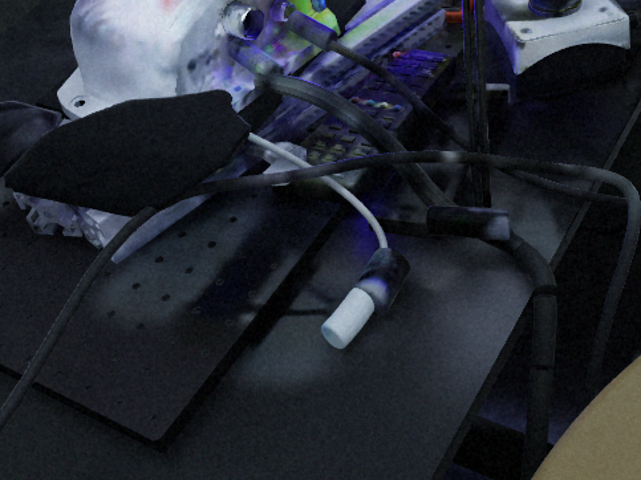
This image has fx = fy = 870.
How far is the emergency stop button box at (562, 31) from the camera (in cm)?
64.6
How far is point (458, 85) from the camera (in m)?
0.647
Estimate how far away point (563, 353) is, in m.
1.339
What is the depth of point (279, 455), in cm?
47.2
